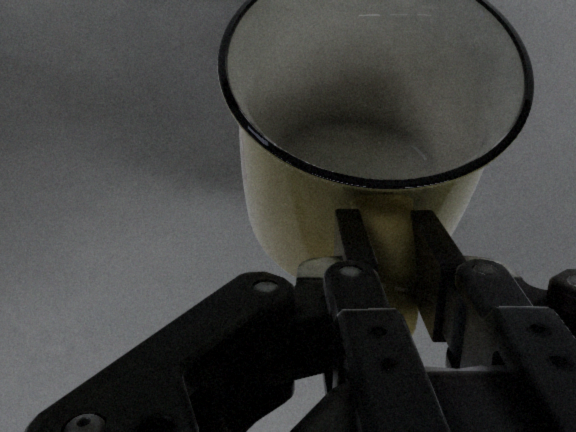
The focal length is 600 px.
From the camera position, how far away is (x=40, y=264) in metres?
0.331

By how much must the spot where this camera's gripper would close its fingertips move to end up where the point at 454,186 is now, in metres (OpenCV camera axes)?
(0.022, -0.016, 0.003)

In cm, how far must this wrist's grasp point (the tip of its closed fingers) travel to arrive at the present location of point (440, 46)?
8.4

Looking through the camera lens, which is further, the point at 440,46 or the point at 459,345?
the point at 440,46

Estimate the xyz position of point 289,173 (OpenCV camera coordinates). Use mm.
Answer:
(0, -13, 176)

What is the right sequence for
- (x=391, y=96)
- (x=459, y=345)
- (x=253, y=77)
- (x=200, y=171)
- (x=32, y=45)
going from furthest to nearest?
1. (x=200, y=171)
2. (x=32, y=45)
3. (x=391, y=96)
4. (x=253, y=77)
5. (x=459, y=345)

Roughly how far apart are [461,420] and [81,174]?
0.259 metres

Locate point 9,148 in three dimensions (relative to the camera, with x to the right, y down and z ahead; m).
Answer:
(-0.136, -0.033, 0.296)

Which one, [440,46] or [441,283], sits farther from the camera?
[440,46]

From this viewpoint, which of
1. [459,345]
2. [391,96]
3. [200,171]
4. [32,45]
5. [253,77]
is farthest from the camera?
[200,171]

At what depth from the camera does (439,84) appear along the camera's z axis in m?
0.227

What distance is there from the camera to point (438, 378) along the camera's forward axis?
98 millimetres

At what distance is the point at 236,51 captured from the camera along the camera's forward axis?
0.187 metres

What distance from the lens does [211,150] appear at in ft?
0.995

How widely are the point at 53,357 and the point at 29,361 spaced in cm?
1.5

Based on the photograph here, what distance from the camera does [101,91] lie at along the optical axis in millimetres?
285

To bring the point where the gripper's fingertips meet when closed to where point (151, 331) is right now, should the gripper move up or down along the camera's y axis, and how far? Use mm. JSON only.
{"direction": "down", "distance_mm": 62}

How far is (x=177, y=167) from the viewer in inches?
12.08

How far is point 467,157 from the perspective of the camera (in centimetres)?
22.0

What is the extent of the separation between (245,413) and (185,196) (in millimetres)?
207

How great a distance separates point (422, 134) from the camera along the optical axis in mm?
252

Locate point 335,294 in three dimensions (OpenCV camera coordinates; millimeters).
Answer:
(10, 16, 119)

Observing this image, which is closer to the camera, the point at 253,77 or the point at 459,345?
the point at 459,345

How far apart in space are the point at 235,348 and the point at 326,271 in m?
0.026

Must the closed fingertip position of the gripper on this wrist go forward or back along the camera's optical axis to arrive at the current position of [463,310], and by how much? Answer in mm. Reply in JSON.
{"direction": "back", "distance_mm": 46}

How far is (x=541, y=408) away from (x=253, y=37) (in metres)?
0.149

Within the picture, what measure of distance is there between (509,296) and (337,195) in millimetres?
66
